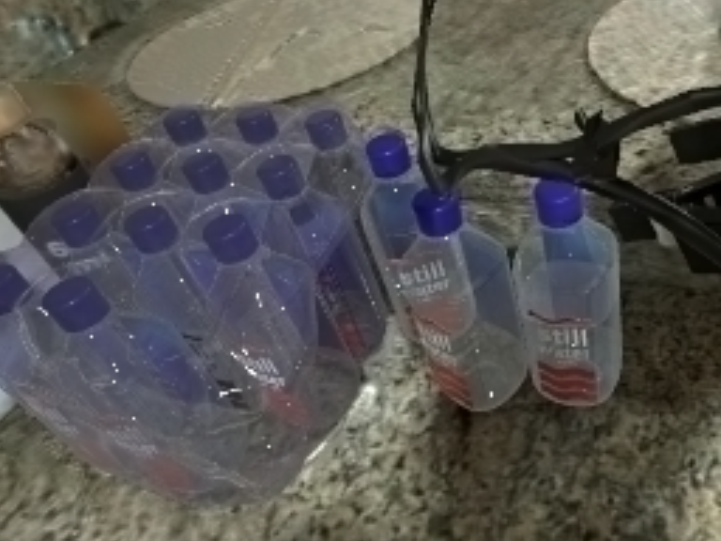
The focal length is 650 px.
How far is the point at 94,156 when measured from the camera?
2.133 feet

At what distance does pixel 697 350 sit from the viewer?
45.3 centimetres

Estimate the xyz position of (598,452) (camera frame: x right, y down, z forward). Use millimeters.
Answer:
(167, 126, 423)

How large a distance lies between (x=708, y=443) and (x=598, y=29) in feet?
1.445

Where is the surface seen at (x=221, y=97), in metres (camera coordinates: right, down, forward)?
(-0.129, -0.181, 0.731)

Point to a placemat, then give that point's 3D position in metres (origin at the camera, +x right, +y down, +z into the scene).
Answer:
(299, 49), at (-0.055, -0.254, 0.782)

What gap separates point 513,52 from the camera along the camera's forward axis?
2.157ft

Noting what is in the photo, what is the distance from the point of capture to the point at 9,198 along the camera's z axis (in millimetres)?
585

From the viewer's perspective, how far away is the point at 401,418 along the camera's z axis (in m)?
0.503

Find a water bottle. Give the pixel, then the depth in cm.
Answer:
(567, 333), 39.7 cm

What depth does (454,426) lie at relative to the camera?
48.0 cm

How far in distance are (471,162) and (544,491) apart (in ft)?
1.096

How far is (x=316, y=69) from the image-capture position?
72.8cm

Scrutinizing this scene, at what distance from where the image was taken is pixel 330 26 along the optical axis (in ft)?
2.673
